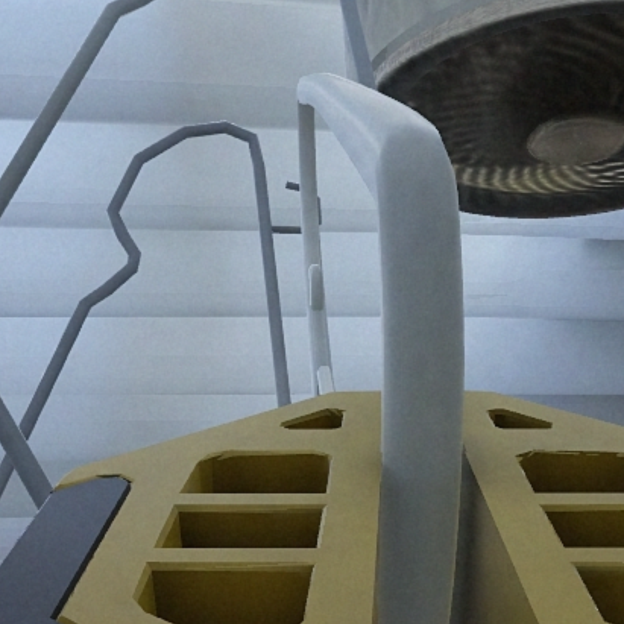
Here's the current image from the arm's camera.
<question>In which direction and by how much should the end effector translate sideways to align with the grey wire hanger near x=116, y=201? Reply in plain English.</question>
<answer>The side offset from the fingertips to the grey wire hanger near x=116, y=201 works out to 10.2 cm left.</answer>
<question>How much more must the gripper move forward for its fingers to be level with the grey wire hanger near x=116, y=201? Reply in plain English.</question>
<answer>The gripper's remaining advance to be level with the grey wire hanger near x=116, y=201 is 39.0 cm.</answer>
